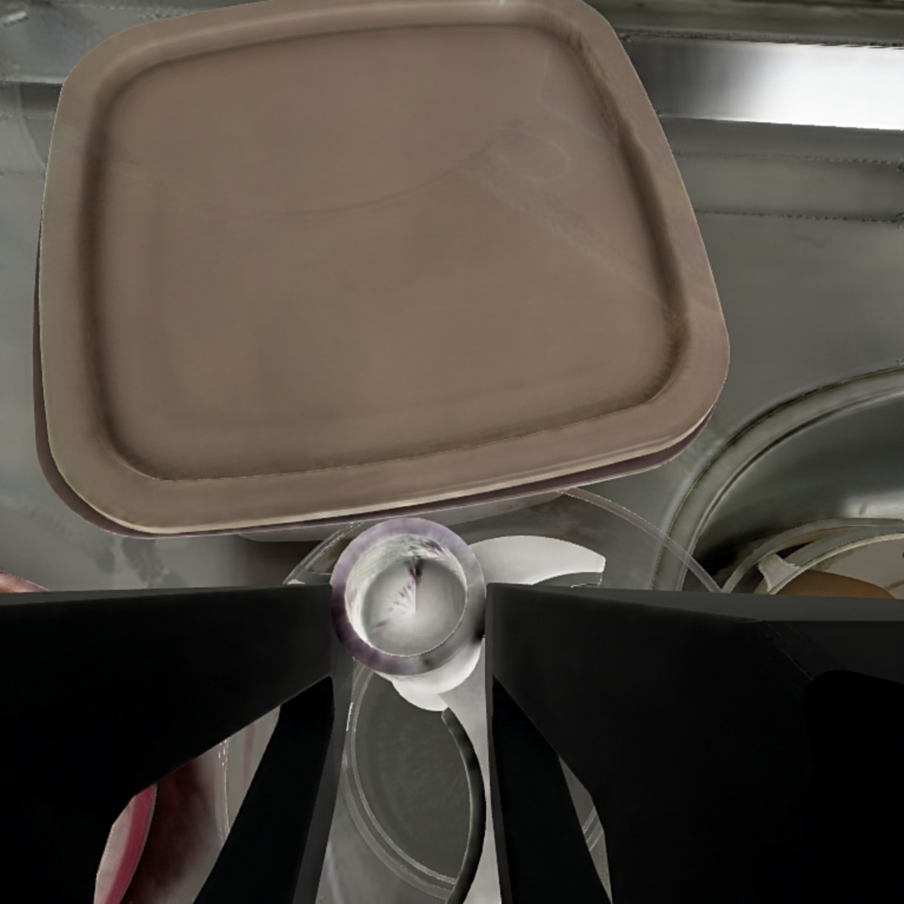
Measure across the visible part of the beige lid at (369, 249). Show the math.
True span ≈ 16.3 cm
Endpoints: (38, 293), (691, 207)
Apparent span = √((691 − 38)² + (293 − 207)²) = 659 px
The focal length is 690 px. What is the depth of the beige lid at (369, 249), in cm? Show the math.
Distance from the camera = focal length × true span / apparent span = 690 × 16.3 / 659 = 17.1 cm
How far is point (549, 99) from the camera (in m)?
0.200
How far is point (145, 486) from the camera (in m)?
0.148
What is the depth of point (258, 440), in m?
0.159
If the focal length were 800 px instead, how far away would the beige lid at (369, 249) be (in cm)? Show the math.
Distance from the camera = focal length × true span / apparent span = 800 × 16.3 / 659 = 19.8 cm
